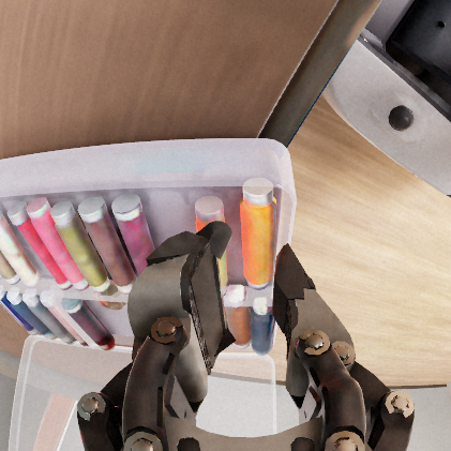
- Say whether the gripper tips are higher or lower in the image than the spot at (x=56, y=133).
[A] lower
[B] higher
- [A] lower
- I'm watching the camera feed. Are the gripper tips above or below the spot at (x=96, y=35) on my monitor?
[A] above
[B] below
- [B] below
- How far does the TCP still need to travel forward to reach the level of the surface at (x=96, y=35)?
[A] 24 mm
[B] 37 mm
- [B] 37 mm
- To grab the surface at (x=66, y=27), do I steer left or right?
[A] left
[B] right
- [A] left
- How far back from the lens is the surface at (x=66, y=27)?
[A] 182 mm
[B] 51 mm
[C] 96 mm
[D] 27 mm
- [C] 96 mm
